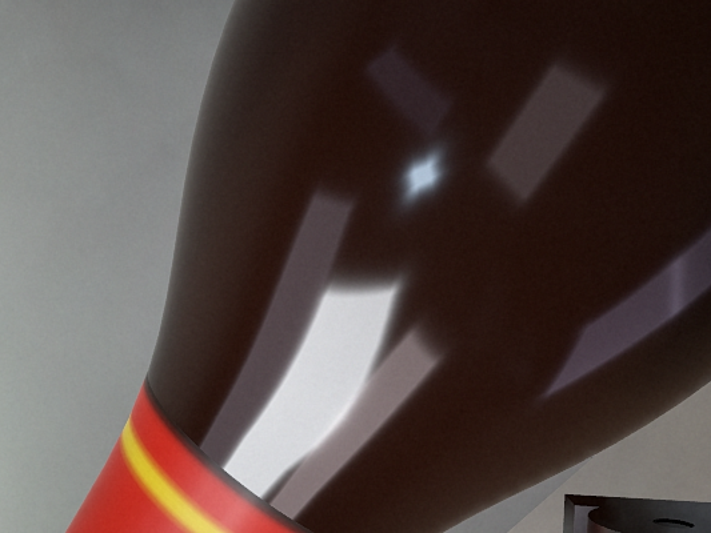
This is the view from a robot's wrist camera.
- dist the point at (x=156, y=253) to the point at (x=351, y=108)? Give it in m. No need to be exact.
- Roughly 0.56 meters in a straight line.
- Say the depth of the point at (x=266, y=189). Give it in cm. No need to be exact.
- Depth: 9 centimeters.
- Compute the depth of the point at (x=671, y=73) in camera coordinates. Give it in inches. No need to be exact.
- 3 inches from the camera.
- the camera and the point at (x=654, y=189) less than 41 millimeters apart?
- No.
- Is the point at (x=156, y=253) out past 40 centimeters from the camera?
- Yes.
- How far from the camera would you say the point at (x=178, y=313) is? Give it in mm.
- About 98 millimeters from the camera.
